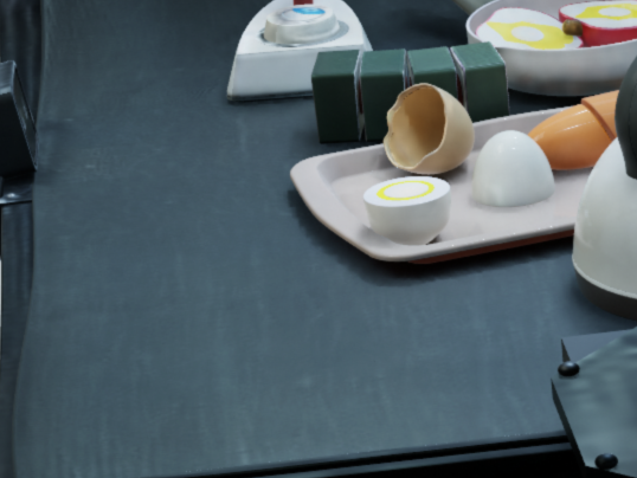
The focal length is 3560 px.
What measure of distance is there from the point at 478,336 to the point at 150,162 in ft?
0.981

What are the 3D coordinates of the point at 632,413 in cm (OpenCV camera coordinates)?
(11.6, 6.4, 130.9)

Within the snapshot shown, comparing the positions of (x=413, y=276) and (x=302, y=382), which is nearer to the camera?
(x=302, y=382)

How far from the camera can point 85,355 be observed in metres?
1.530

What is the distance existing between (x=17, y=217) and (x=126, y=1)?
339mm

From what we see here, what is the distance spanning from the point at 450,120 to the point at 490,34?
0.466 feet

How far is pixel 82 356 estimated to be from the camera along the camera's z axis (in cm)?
152.9

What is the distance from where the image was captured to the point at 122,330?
155.2cm

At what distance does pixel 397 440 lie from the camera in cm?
141.7

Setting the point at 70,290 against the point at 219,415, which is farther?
the point at 70,290

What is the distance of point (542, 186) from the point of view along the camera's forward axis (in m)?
1.647

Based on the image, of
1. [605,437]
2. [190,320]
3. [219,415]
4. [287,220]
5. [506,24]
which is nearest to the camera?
[605,437]

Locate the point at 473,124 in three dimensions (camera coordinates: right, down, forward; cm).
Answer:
(7.5, -5.5, 172.4)

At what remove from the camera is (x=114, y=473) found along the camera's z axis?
55.58 inches

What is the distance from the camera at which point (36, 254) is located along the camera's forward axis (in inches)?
64.86

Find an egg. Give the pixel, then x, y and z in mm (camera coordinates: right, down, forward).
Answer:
(412, 218), at (42, -9, 1587)

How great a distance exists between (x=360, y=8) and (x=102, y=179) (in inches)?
10.87

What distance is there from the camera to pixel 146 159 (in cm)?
176.1
